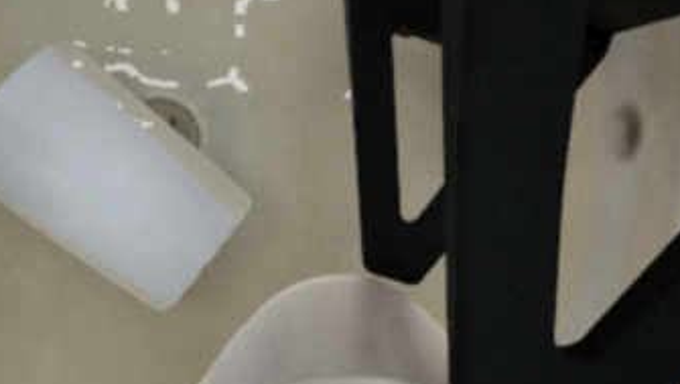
1. Identify the one closer to the camera: pixel (471, 72) or pixel (642, 124).
1. pixel (642, 124)
2. pixel (471, 72)
2
2. From the camera's point of view, which is nearer: pixel (388, 59) or pixel (45, 82)?
1. pixel (45, 82)
2. pixel (388, 59)
2
3. How far does the white cup at (134, 216) lie from the point of view of this shot?
1. 25.5 cm
2. 53.2 cm
3. 12.2 cm
1
